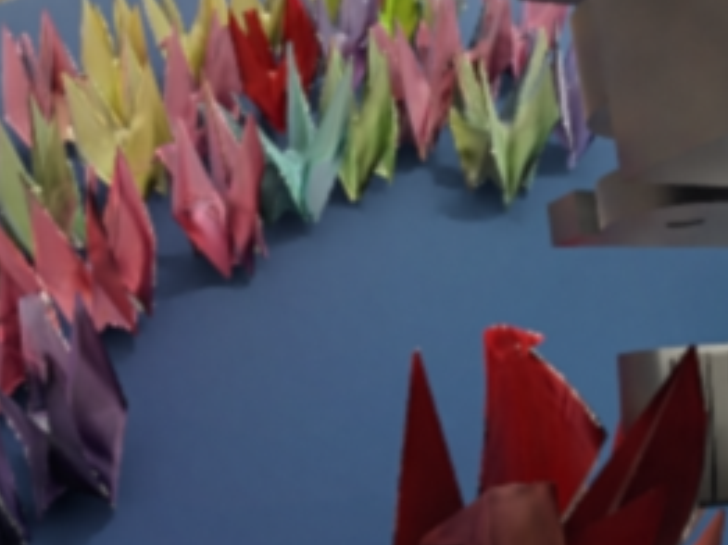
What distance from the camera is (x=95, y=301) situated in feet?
0.91

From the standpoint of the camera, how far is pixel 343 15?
422mm

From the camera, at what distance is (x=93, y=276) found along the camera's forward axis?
0.884ft

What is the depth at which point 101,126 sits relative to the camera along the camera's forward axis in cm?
32.1

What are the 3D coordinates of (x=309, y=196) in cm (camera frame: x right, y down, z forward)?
(-2.1, -2.9, 33.5)

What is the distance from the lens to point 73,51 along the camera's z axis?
0.48 meters

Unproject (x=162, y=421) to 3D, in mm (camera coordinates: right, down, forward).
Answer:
(-63, 46, 265)

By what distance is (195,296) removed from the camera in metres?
0.31

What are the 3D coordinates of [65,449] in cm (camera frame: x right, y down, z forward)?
(-7.9, 4.5, 21.8)

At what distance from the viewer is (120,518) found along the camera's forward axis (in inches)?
9.25

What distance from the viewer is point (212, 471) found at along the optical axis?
251 mm

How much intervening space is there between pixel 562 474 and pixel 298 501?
0.445ft

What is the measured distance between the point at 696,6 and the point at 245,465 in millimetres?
227

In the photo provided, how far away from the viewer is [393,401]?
0.28 m
